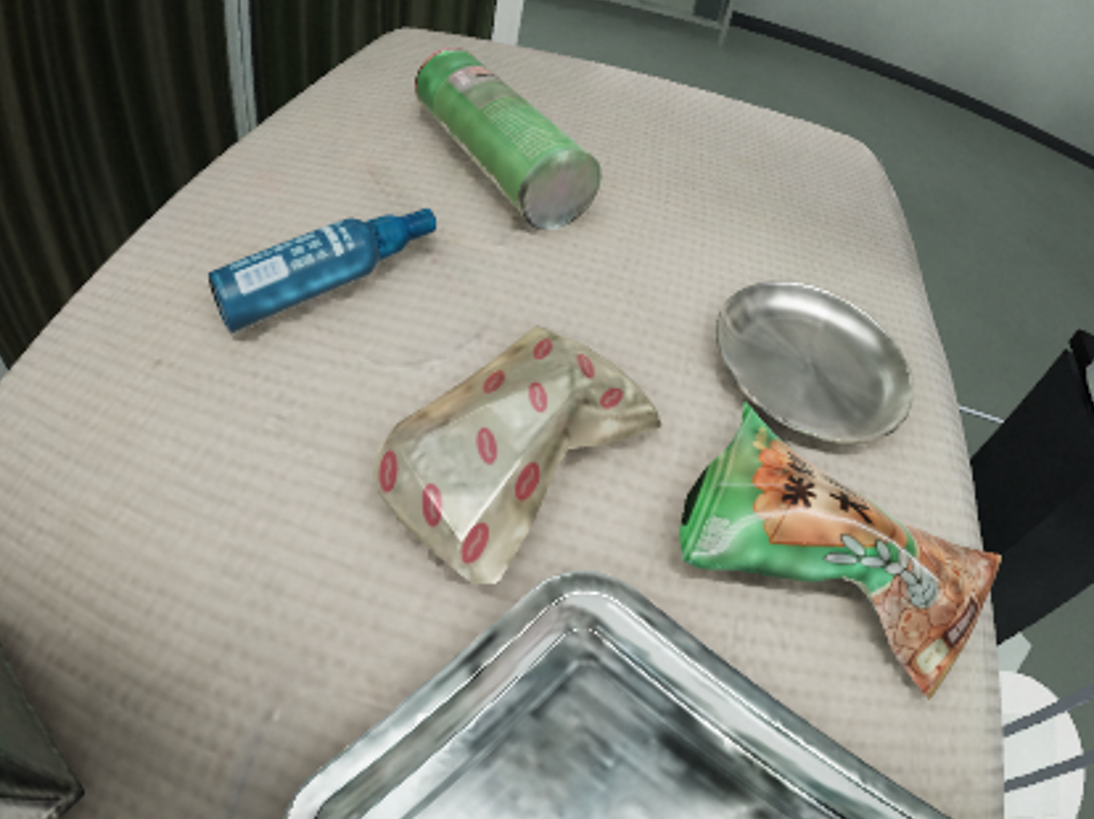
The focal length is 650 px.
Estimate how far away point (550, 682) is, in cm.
24.6
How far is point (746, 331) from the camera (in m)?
0.428
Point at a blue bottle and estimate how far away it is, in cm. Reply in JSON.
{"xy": [305, 270], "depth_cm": 34.5}
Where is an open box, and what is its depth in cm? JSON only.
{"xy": [40, 772], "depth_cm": 12.8}
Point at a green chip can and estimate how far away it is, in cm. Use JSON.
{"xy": [463, 83], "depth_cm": 48.7}
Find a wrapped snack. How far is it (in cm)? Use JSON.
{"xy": [450, 492], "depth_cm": 26.7}
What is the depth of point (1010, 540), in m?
0.501
